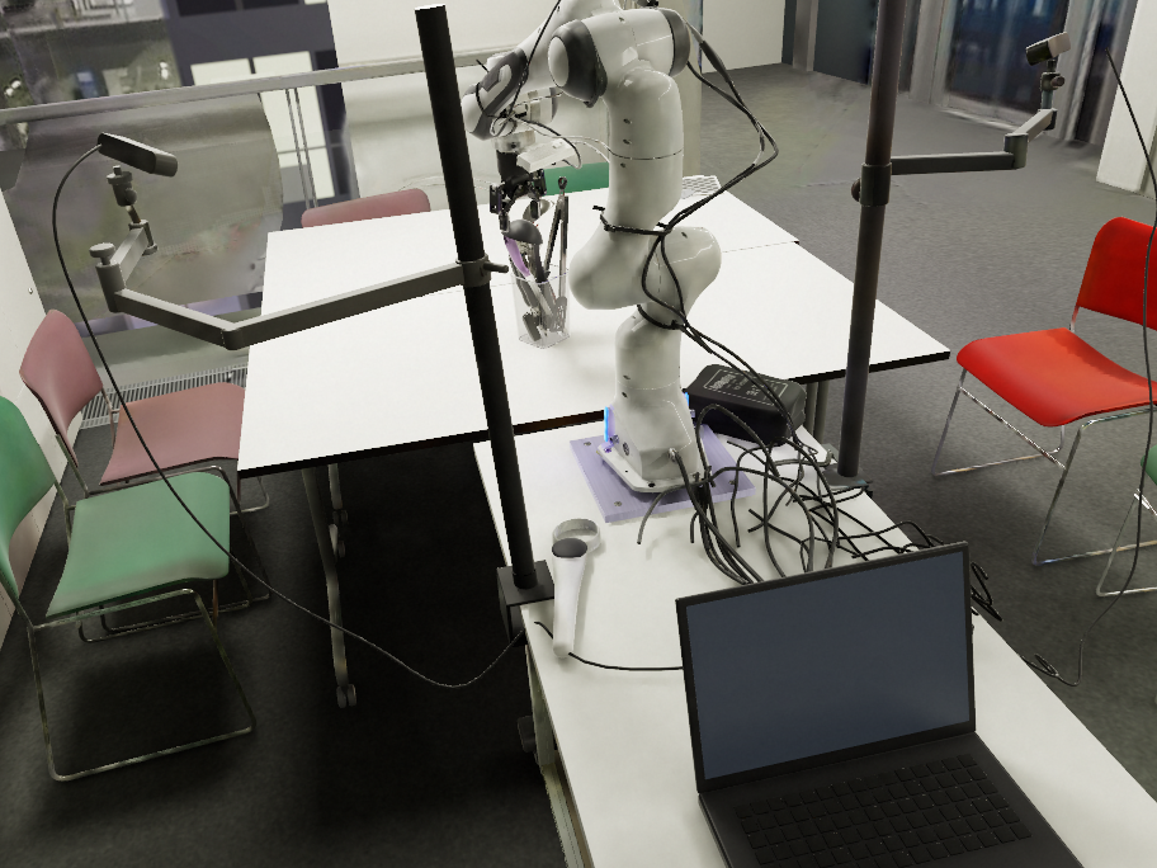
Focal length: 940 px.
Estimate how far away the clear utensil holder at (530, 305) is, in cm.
219.3
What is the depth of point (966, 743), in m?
1.08
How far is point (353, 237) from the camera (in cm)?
297.0
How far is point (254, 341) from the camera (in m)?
1.05
